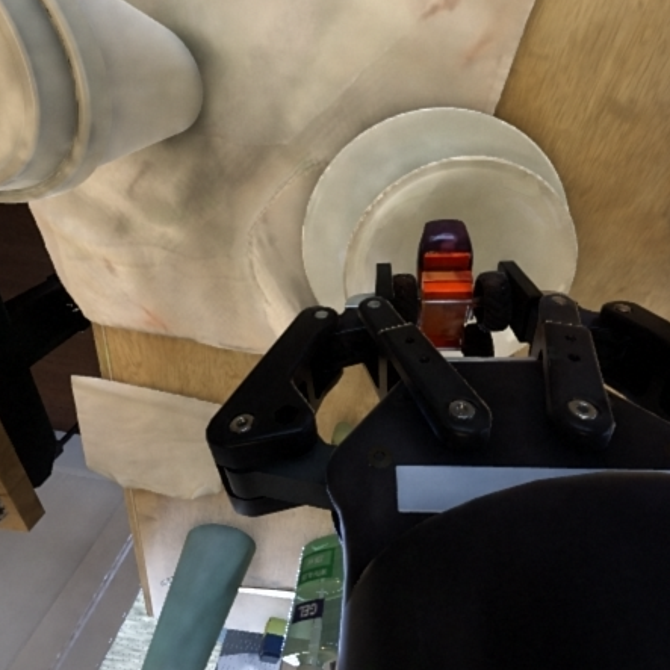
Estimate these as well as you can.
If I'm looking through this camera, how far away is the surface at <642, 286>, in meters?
The camera is 0.223 meters from the surface at <642, 286>.
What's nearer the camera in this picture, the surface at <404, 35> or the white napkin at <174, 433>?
The surface at <404, 35> sits closer.
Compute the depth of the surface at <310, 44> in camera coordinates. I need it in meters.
Roughly 0.170 meters from the viewpoint.
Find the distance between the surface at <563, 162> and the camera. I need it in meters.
The surface at <563, 162> sits about 0.185 meters away.
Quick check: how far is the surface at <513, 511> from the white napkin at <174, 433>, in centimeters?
Somewhere around 39.3 centimeters.
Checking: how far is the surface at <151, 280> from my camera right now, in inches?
I'd estimate 11.0 inches.
